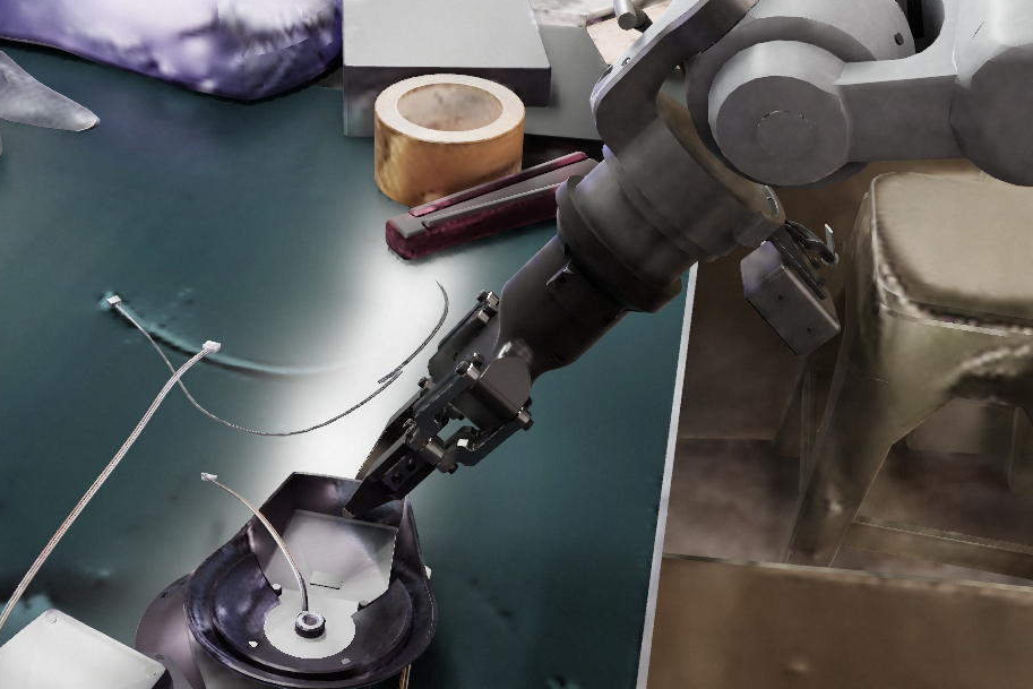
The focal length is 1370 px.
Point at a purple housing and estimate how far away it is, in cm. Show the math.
Location: (359, 629)
Endpoints: (188, 580), (428, 580)
Apparent size = 428 - 188 = 240 px
Actual size ≈ 11.2 cm
Depth = focal length * actual size / apparent size = 1370 * 11.2 / 240 = 63.9 cm
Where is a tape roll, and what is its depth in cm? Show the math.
Location: (479, 131)
Endpoints: (374, 141), (522, 141)
Apparent size = 522 - 374 = 148 px
Actual size ≈ 10.9 cm
Depth = focal length * actual size / apparent size = 1370 * 10.9 / 148 = 100.9 cm
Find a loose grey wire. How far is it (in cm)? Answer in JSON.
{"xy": [398, 372], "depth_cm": 83.8}
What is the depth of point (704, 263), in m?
1.77
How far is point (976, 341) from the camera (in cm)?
142.1
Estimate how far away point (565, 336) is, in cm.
61.9
